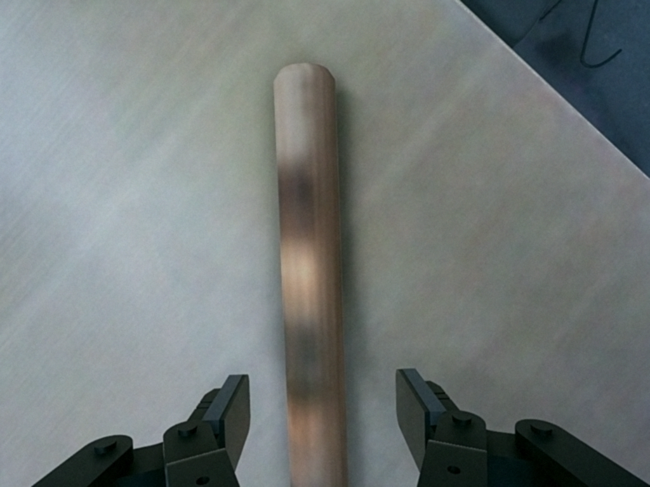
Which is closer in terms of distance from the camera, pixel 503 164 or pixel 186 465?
pixel 186 465

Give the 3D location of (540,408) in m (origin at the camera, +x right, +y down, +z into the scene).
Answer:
(0.108, 0.083, 0.189)

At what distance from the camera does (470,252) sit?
0.185 metres

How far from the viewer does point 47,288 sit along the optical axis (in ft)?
0.591

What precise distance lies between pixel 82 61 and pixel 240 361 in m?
0.160

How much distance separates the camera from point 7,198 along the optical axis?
0.178m

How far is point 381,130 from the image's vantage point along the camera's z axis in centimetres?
18.1

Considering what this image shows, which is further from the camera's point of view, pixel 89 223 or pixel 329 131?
pixel 89 223

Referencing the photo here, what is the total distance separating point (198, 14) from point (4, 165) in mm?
115

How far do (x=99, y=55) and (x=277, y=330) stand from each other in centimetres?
15.4

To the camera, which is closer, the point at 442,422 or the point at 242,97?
the point at 442,422

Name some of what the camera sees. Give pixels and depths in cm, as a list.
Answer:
- wooden rolling pin [298,95]: 15.2 cm

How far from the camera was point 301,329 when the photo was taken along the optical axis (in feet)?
0.516

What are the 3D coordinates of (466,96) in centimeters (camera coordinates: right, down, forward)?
(6.8, -7.1, 18.1)

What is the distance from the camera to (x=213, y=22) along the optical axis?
0.176m

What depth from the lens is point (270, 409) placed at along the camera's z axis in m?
0.186

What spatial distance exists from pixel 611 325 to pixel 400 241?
4.51 inches

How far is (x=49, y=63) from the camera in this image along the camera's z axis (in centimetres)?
17.5
